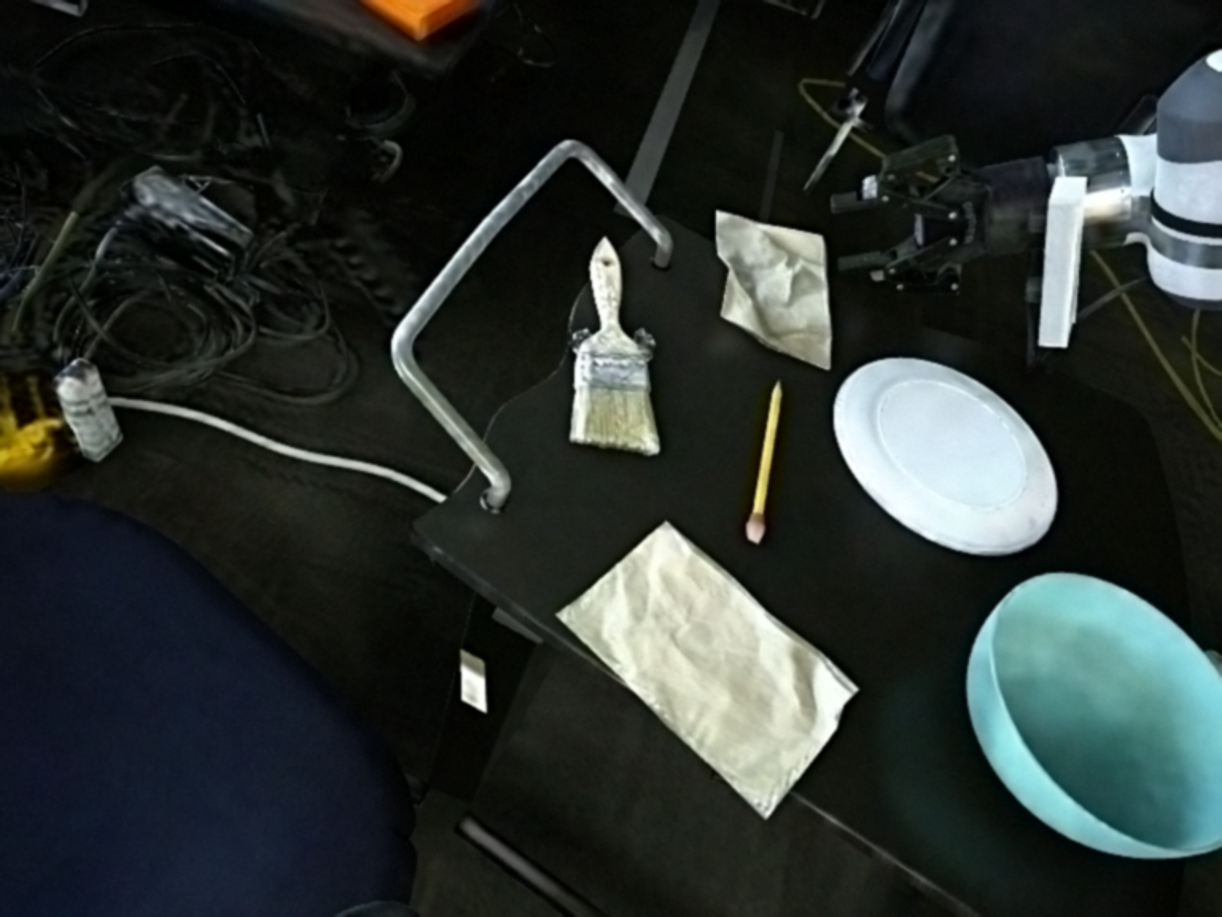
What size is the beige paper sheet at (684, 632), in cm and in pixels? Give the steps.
Actual size: about 16.3 cm
Edges: (614, 566), (814, 756)
Apparent size = sqrt((814 - 614)^2 + (756 - 566)^2) = 276 px
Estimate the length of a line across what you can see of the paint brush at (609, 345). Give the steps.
Actual size: about 6.3 cm
Edges: (571, 345), (655, 346)
Apparent size = sqrt((655 - 571)^2 + (346 - 345)^2) = 84 px
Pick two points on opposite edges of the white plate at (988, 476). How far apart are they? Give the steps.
Actual size: about 19.0 cm
Edges: (845, 380), (1045, 531)
Apparent size = sqrt((1045 - 845)^2 + (531 - 380)^2) = 251 px
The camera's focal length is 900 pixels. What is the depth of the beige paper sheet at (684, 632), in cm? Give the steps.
Depth = focal length * actual size / apparent size = 900 * 16.3 / 276 = 53.2 cm
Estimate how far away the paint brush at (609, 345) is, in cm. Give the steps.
Depth = focal length * actual size / apparent size = 900 * 6.3 / 84 = 67.5 cm
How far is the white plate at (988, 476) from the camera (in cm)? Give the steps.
Depth = focal length * actual size / apparent size = 900 * 19.0 / 251 = 68.1 cm
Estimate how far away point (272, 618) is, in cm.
120.4
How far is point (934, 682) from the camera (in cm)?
58.1
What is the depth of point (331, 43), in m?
1.104
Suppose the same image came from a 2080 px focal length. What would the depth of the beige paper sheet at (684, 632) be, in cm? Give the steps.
Depth = focal length * actual size / apparent size = 2080 * 16.3 / 276 = 122.8 cm
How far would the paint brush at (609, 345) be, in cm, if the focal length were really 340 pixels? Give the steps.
Depth = focal length * actual size / apparent size = 340 * 6.3 / 84 = 25.5 cm
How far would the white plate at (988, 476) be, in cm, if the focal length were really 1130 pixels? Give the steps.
Depth = focal length * actual size / apparent size = 1130 * 19.0 / 251 = 85.5 cm
